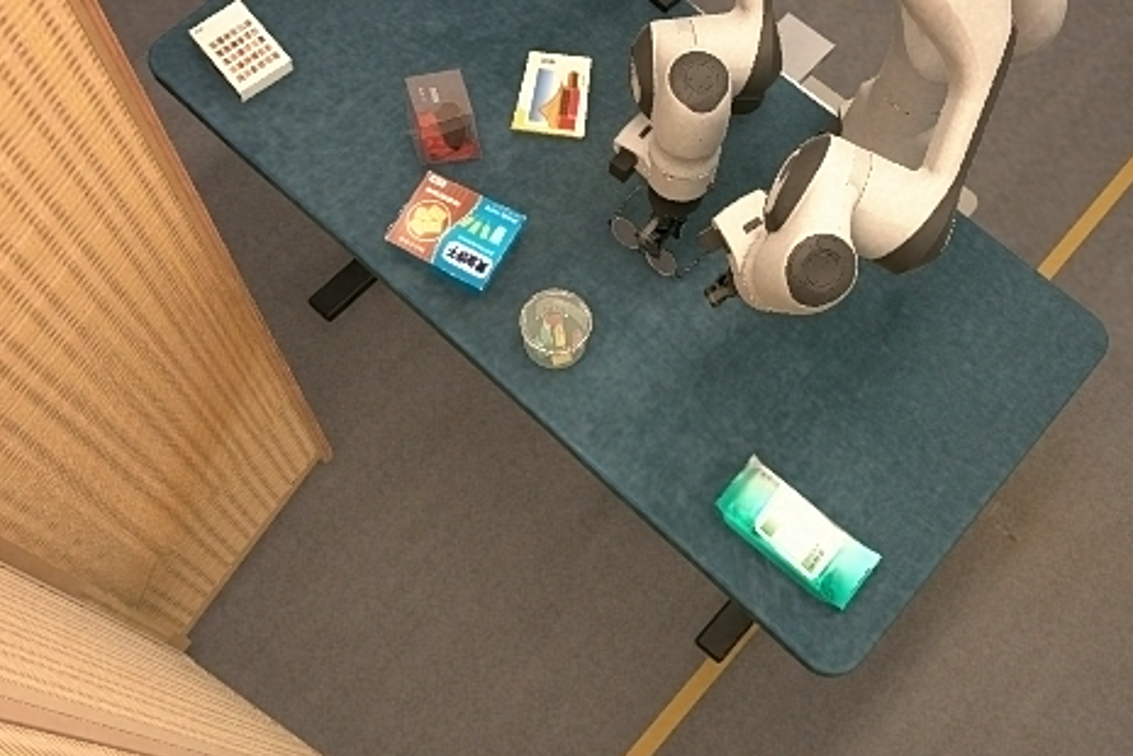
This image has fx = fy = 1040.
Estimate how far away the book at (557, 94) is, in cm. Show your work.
Physical size: about 10.2 cm
Opposite edges: (521, 90), (586, 98)
Size in pixels = sqrt((586 - 521)^2 + (98 - 90)^2) = 65 px
Distance from the camera = focal length * physical size / size in pixels = 1040 * 10.2 / 65 = 163.2 cm
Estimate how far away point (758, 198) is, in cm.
113.0
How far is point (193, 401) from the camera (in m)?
1.582
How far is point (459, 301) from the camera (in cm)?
150.8
